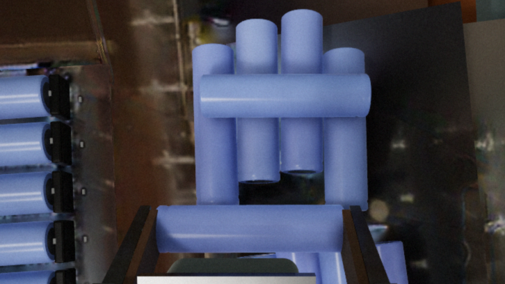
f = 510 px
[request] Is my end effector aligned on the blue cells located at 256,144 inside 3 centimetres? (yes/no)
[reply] yes
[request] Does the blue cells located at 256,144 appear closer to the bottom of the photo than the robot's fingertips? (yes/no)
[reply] no
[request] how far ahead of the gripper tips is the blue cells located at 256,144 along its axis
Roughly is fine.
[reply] about 4 centimetres
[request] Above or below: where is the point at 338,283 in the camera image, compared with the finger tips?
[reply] below
